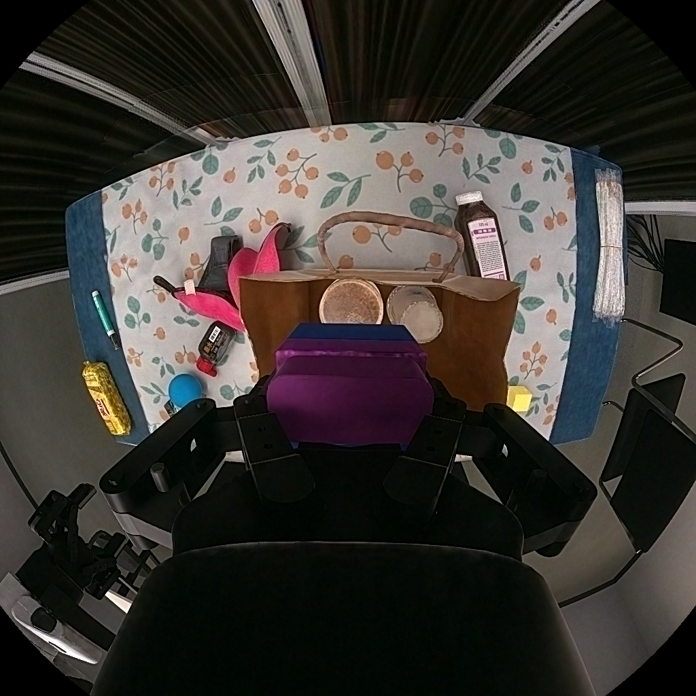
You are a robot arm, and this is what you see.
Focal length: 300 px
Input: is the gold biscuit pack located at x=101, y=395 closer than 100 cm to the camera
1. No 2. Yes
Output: 2.
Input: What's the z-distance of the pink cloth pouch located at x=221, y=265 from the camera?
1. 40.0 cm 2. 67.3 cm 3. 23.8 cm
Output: 1.
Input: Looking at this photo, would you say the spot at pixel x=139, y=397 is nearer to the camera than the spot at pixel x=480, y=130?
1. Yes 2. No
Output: 2.
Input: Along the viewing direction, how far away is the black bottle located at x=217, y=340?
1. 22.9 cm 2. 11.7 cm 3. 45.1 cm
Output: 3.
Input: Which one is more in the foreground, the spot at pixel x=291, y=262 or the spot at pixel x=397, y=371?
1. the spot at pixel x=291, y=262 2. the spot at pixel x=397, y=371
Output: 2.
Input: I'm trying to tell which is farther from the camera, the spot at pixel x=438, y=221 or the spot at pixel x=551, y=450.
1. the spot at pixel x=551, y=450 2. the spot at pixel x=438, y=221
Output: 2.
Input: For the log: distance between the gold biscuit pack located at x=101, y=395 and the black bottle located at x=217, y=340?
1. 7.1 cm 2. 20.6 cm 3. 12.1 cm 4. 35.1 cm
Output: 4.
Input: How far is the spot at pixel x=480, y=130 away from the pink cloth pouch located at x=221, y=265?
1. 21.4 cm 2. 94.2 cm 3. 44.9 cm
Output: 3.
